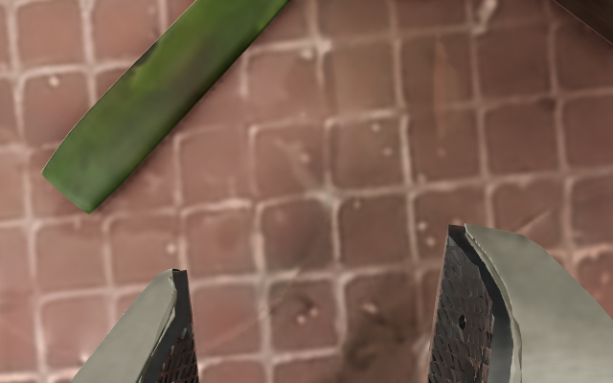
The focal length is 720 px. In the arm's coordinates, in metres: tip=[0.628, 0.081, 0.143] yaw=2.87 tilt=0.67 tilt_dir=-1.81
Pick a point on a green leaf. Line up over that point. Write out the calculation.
Green leaf: pixel (160, 96)
Going straight down, the gripper lands at: (321, 252)
Error right in the image ~ -0.047 m
Error up in the image ~ 0.047 m
Image right, in the arm's axes = (cos(yaw), sin(yaw)) = (cos(2.87), sin(2.87)) = (-0.963, 0.268)
Image up, in the arm's axes = (-sin(yaw), cos(yaw)) = (-0.268, -0.963)
Move = error right * image right + error up * image up = -0.047 * (-0.963, 0.268) + 0.047 * (-0.268, -0.963) = (0.033, -0.058) m
Goal = tip + move = (0.628, 0.081) + (0.033, -0.058) = (0.661, 0.023) m
Distance to move = sqrt(0.033**2 + (-0.058)**2) = 0.067 m
Lined up to begin with (within 0.02 m)? 0.067 >= 0.02, so no
